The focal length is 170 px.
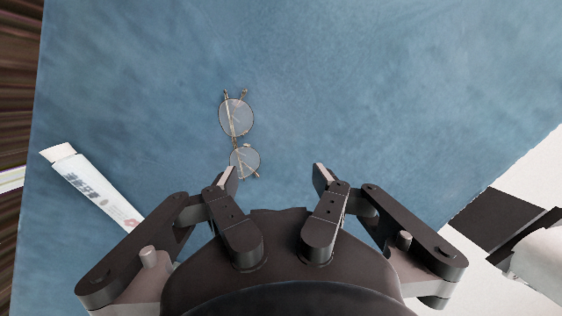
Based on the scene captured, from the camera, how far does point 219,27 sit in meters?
0.212

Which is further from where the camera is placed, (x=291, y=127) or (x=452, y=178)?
(x=452, y=178)

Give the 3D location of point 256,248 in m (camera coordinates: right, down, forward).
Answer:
(-0.008, 0.032, 0.058)

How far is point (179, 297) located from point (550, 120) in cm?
53.8

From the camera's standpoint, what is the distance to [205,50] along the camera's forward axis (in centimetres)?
22.0

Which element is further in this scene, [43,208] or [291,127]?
[43,208]

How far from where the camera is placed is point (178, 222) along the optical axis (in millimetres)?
101

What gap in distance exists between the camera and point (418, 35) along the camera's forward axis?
0.224 meters

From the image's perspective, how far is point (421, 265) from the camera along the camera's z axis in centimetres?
6.6

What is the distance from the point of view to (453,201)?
323 millimetres

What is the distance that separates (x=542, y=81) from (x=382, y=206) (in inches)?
15.98

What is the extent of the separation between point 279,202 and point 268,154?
0.318 feet

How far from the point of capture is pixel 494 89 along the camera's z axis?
0.253 m

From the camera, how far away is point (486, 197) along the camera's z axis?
42.6 centimetres

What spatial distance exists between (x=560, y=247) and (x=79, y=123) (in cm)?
86.4

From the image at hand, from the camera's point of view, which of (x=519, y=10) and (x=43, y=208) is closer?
(x=519, y=10)

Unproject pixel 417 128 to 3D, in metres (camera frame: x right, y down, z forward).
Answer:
(0.223, -0.048, 0.269)

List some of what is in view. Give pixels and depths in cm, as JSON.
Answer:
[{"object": "glasses", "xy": [234, 121], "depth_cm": 23.2}, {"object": "white toothpaste tube", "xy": [77, 163], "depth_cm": 24.6}]
